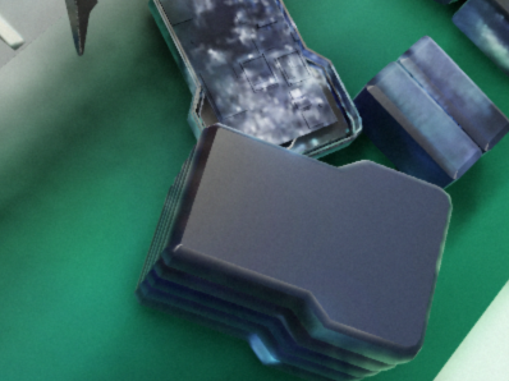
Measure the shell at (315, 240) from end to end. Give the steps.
True size: about 14.3 cm
Opposite edges: (179, 195), (437, 281)
Apparent size = sqrt((437 - 179)^2 + (281 - 195)^2) = 272 px
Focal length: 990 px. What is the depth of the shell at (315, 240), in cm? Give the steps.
Distance = focal length * true size / apparent size = 990 * 14.3 / 272 = 52.0 cm
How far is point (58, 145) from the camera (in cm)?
62.4
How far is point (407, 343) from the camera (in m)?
0.510
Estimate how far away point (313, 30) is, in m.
0.698
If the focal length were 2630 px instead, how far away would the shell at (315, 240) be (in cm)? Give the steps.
Distance = focal length * true size / apparent size = 2630 * 14.3 / 272 = 138.3 cm
